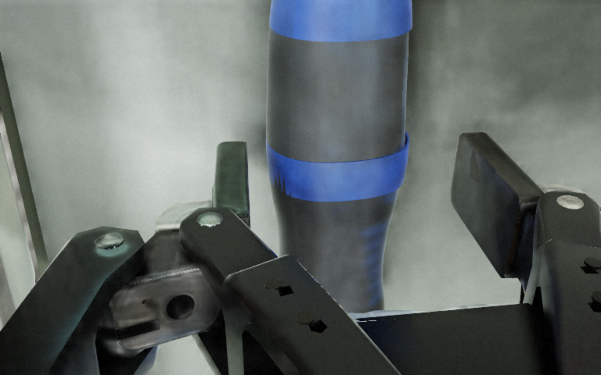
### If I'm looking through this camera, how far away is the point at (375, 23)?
about 133 mm

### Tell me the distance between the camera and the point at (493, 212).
about 141 mm

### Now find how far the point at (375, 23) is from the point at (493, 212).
about 51 mm

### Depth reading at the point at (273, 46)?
about 142 mm

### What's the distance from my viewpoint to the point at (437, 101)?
about 177 mm

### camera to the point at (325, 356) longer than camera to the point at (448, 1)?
no

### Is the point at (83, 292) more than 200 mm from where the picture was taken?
no

